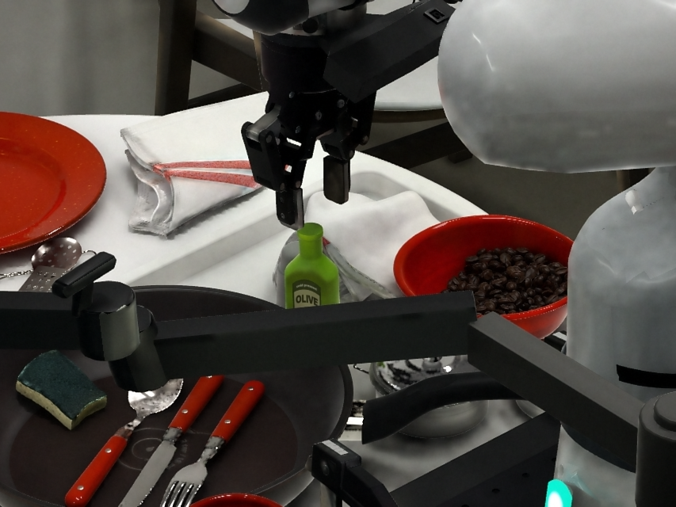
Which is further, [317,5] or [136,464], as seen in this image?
[136,464]

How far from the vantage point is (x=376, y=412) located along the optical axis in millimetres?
2102

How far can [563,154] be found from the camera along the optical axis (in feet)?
4.711

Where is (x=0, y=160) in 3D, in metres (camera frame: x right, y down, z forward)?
(-0.313, -0.086, 2.553)

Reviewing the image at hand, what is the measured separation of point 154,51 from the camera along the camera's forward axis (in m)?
3.822

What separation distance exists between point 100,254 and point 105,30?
248.5 centimetres

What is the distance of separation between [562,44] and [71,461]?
835 mm

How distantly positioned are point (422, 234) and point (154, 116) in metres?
0.411

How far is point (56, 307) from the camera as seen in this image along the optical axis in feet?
4.264

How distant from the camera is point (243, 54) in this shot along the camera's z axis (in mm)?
3406

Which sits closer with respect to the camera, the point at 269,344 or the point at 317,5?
the point at 269,344

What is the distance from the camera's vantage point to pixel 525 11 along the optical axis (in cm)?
142.1

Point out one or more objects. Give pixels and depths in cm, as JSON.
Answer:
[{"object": "small steel utensil", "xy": [49, 255], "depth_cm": 240.3}, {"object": "fork", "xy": [245, 400], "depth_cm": 217.8}, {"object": "red handled utensil", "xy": [143, 408], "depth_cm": 218.9}, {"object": "dark green sponge", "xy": [43, 383], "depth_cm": 218.3}]

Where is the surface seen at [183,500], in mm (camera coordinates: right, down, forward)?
(-116, 185, 2069)

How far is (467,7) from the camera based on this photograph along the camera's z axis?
1442 millimetres

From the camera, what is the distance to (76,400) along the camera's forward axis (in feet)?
7.135

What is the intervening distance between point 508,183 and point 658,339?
245.0 centimetres

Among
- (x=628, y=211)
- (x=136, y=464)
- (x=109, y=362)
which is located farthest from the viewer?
(x=136, y=464)
